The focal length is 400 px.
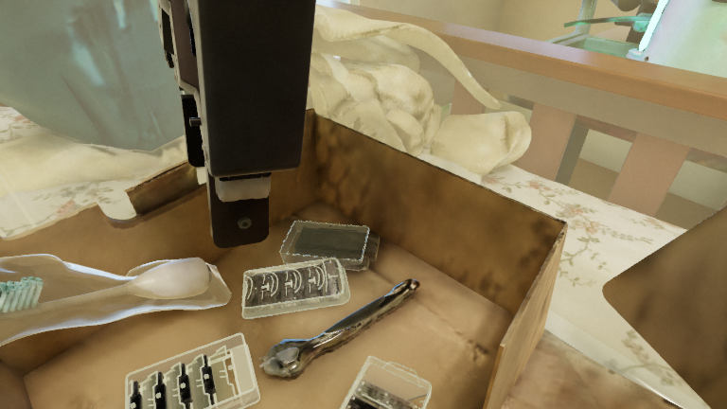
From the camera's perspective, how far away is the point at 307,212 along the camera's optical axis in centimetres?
40.7

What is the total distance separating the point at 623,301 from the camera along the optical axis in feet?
0.790

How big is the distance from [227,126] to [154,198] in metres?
0.230

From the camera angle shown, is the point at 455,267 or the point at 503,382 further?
the point at 455,267

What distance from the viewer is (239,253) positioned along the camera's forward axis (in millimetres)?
365

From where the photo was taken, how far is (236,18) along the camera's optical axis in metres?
0.092

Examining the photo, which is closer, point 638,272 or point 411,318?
point 638,272

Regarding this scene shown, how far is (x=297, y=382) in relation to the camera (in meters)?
0.267

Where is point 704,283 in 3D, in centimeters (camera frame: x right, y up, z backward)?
(17.1, -4.0, -20.2)

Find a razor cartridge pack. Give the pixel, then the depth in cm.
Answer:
(193, 389), 26.0 cm

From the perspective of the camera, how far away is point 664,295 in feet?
0.722

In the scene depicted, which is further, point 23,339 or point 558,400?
point 23,339

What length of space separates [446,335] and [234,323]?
0.159 metres

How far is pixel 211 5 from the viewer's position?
8.8 cm

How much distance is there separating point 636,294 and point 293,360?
0.211m

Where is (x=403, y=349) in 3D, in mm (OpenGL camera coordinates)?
(28, -102, -282)

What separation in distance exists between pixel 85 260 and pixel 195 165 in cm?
13.6

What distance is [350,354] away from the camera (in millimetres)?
281
